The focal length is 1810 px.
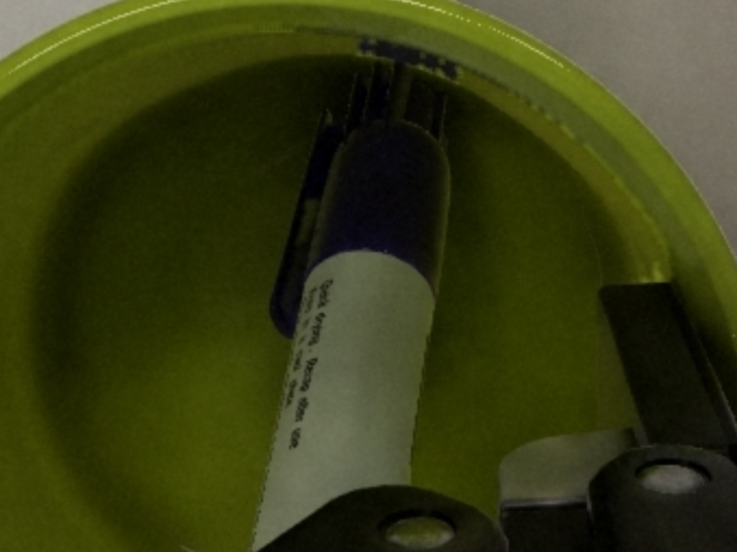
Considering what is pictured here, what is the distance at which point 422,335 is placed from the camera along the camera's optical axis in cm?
19.9

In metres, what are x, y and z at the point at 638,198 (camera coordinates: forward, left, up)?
(0.157, -0.024, 0.007)

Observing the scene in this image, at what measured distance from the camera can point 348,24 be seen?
0.155m

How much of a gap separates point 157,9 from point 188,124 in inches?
3.57

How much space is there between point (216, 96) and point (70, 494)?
56 mm

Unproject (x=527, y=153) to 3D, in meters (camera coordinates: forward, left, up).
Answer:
(0.241, -0.021, 0.016)

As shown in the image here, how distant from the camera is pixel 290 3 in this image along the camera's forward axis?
0.498ft

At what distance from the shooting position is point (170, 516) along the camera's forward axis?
0.825 ft

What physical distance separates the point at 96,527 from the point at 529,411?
0.060m

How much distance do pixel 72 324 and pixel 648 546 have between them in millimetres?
144

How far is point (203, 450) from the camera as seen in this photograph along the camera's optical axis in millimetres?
250

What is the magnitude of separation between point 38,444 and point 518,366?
0.065m

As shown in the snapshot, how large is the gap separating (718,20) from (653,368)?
10.9cm

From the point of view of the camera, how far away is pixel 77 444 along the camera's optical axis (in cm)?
24.9

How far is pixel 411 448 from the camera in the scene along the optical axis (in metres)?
0.189

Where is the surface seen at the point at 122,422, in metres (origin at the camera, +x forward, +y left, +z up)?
(0.250, 0.034, -0.020)

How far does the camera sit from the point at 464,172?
0.241 meters

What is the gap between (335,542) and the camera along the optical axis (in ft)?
0.394
